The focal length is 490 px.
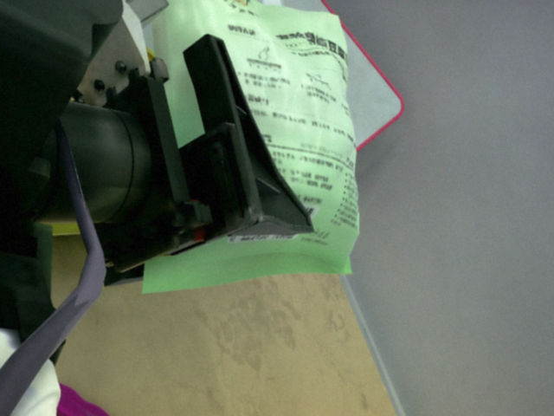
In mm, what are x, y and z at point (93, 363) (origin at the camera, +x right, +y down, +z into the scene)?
(-184, 156, 492)

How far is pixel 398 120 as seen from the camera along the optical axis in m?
0.873

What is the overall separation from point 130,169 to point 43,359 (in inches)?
5.08

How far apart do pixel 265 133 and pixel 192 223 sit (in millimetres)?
97

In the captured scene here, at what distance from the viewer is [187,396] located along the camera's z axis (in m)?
0.546

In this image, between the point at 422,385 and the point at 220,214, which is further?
the point at 422,385

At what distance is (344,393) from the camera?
28.71 inches

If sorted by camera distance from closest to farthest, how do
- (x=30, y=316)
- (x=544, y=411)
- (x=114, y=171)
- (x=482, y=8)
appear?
(x=30, y=316) → (x=114, y=171) → (x=544, y=411) → (x=482, y=8)

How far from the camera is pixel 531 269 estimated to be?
71.4 centimetres

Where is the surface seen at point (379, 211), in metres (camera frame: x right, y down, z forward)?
(0.183, 0.007, 0.884)

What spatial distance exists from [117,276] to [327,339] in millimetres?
535

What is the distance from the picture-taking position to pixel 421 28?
858 mm

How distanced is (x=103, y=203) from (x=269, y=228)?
0.261 feet

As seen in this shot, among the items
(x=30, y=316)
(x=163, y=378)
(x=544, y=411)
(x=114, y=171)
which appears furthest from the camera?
(x=544, y=411)

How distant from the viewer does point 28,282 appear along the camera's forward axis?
0.495 ft

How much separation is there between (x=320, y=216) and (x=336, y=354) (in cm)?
48.4

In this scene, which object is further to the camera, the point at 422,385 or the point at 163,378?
the point at 422,385

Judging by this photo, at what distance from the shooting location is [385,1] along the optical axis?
910 millimetres

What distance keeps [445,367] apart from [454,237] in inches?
8.13

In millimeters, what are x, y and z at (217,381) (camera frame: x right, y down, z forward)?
(-71, 206, 584)

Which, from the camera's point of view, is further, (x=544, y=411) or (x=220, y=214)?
(x=544, y=411)

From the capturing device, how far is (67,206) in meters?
0.211

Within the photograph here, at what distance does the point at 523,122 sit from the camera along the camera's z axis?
2.415 ft
